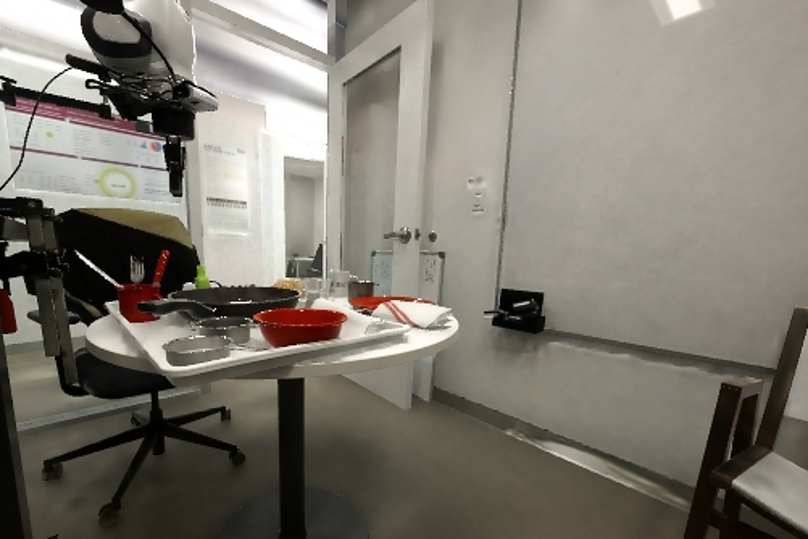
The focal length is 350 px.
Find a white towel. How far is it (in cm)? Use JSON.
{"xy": [408, 315], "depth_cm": 80.4}
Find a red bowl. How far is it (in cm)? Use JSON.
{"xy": [283, 331], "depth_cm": 54.0}
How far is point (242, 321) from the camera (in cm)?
67.2
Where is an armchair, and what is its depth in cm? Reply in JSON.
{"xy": [791, 497], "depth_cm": 74.3}
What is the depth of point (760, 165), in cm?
104.9
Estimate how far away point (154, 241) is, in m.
1.621
